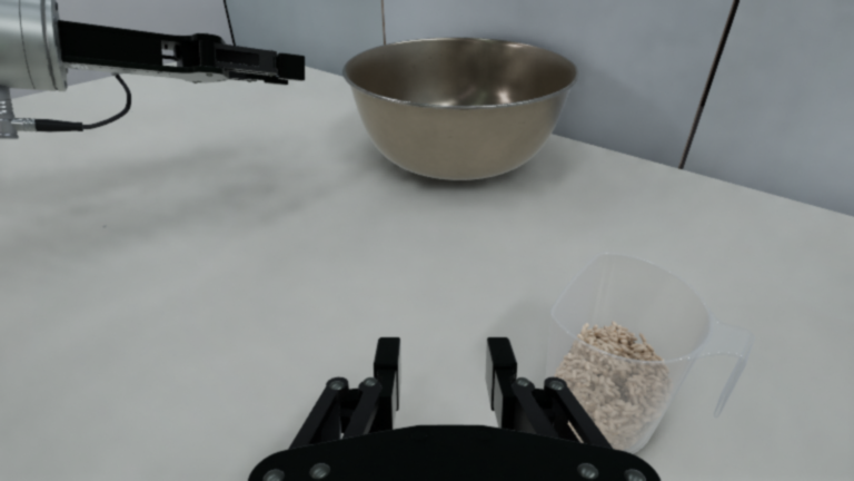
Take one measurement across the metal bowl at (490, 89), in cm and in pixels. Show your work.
Real size: about 17.7 cm
Edge pixels: (357, 108), (562, 108)
Size in pixels = 562 - 357 = 205 px
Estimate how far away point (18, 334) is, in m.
0.296
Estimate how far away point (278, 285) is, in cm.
33.2
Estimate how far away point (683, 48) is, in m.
0.426
